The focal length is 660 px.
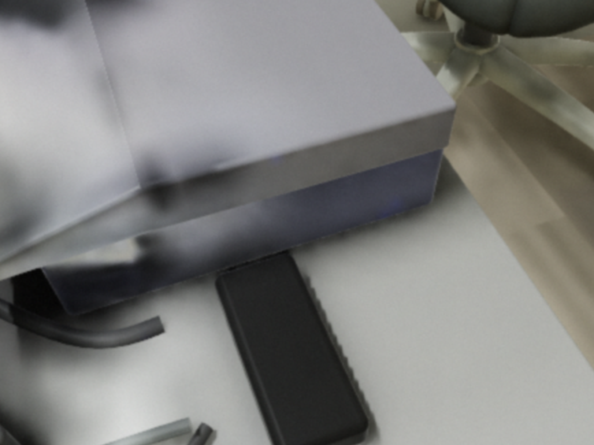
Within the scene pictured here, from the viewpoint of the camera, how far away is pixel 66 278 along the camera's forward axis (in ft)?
0.60

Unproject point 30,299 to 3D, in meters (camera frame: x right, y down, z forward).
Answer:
(-0.084, 0.024, 0.205)

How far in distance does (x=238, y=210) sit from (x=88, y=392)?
0.07 metres

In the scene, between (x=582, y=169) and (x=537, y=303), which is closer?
(x=537, y=303)

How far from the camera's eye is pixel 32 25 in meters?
0.21

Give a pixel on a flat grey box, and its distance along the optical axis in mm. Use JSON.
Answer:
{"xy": [73, 107], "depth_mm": 182}

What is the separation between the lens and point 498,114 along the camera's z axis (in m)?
1.28

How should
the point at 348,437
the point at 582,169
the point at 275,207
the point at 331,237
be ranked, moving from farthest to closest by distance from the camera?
1. the point at 582,169
2. the point at 331,237
3. the point at 275,207
4. the point at 348,437

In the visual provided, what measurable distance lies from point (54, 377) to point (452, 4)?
2.510ft

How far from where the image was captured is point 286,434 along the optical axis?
16.4 cm

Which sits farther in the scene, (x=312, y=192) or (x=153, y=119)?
(x=312, y=192)

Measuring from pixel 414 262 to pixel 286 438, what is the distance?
0.241 feet

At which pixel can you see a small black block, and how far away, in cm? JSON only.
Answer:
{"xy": [314, 407], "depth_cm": 16.9}

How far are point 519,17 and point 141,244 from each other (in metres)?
0.72

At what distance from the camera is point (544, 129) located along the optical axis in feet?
4.11

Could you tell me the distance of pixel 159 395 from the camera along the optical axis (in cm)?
18.5

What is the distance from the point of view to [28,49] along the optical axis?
20.3 centimetres

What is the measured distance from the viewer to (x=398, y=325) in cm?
19.8

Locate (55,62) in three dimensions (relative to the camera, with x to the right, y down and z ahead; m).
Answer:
(-0.073, -0.048, 0.195)
